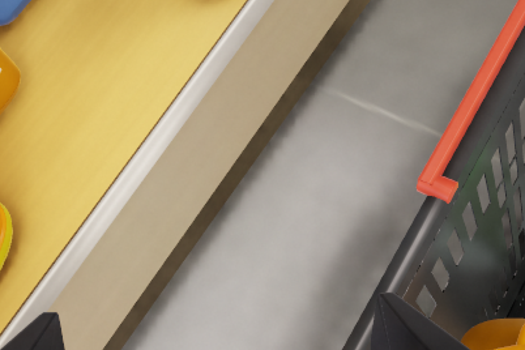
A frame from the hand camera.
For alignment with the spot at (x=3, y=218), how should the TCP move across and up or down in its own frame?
123 mm left, 118 mm down.

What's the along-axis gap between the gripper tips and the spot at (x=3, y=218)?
210 mm.

